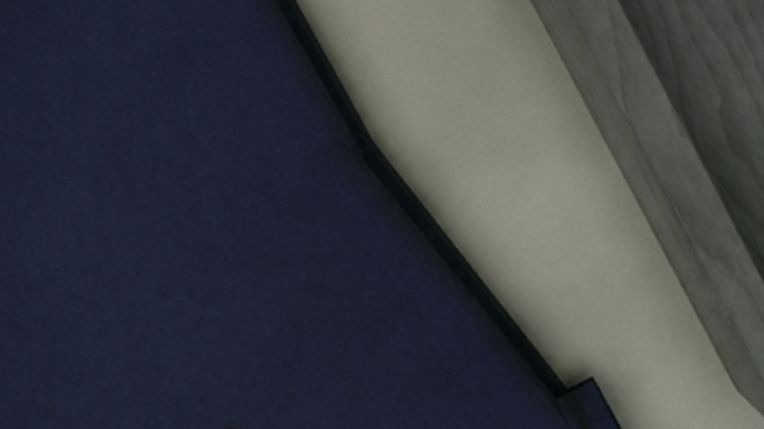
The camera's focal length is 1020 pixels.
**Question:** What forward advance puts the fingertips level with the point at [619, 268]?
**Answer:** Approx. 70 mm

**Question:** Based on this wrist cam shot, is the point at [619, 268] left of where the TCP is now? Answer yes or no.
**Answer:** No

